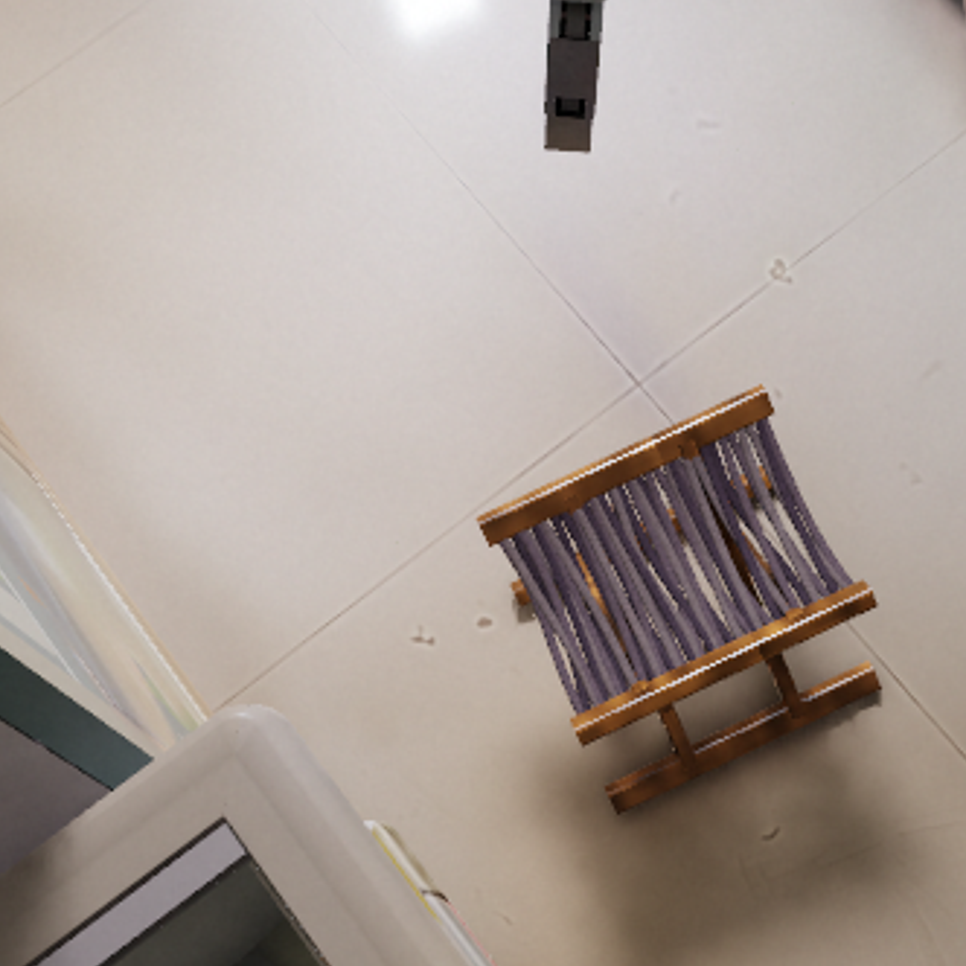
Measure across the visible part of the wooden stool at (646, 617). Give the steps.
True size ≈ 29.2 cm
Opposite edges: (552, 663), (819, 535)
Size in the image = √((819 − 552)² + (663 − 535)²) = 296 px
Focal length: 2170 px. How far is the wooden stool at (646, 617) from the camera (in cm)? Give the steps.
Distance = focal length × true size ÷ size in the image = 2170 × 29.2 ÷ 296 = 214.1 cm
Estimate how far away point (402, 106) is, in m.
2.635
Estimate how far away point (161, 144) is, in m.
2.647
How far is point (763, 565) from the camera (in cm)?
221.1
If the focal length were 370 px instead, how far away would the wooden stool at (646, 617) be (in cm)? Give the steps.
Distance = focal length × true size ÷ size in the image = 370 × 29.2 ÷ 296 = 36.5 cm
